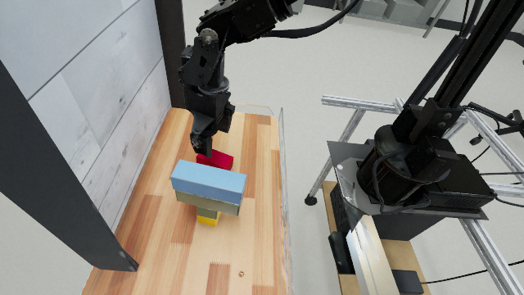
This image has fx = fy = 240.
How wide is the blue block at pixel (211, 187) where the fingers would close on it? 0.039 m
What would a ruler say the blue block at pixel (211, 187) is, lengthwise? 0.089 m
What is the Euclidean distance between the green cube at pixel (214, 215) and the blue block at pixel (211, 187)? 0.071 m
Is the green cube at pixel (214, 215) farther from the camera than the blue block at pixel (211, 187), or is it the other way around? The green cube
